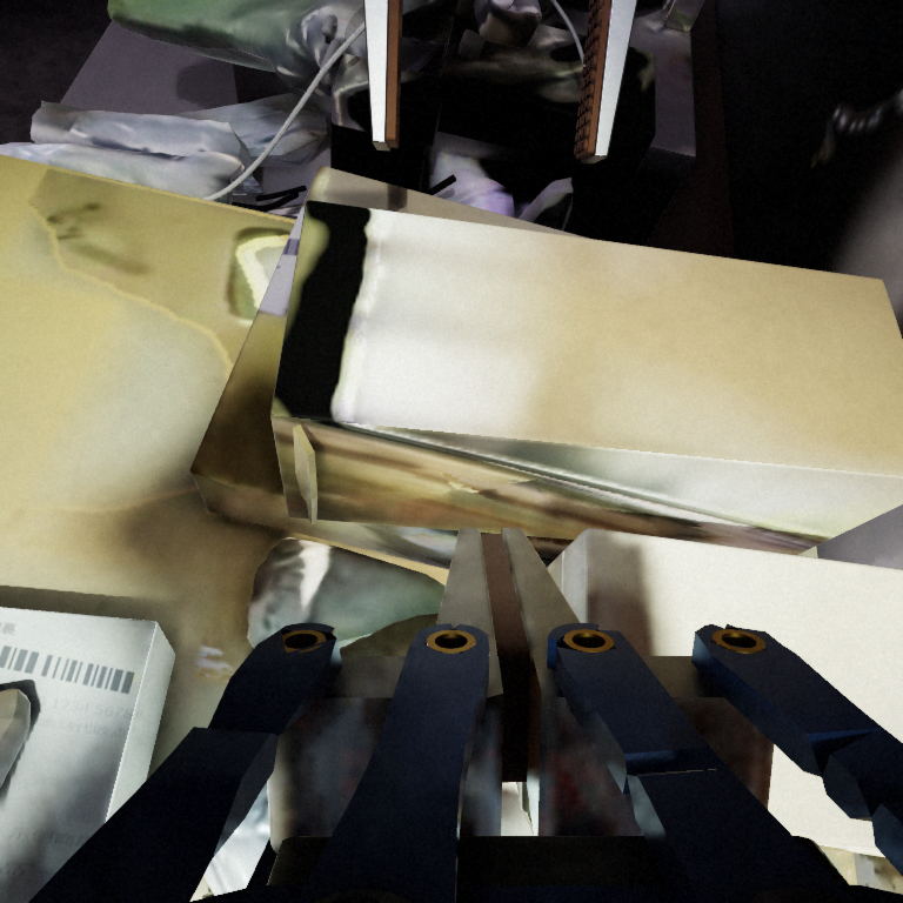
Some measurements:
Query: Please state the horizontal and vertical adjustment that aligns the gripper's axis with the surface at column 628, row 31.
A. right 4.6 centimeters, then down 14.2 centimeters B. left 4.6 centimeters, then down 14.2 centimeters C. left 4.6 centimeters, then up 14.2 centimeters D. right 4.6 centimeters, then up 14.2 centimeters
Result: D
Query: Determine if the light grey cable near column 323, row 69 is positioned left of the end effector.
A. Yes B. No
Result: A
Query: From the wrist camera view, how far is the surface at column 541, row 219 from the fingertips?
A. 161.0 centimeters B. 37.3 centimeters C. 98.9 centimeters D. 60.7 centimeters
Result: B
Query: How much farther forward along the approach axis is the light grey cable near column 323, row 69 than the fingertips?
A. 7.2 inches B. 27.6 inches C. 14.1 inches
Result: C
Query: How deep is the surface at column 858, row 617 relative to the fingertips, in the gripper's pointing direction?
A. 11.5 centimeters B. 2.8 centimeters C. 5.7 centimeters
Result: B
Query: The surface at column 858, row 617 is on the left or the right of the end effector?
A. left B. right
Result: B
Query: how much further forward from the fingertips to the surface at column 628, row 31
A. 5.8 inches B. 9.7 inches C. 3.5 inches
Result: C
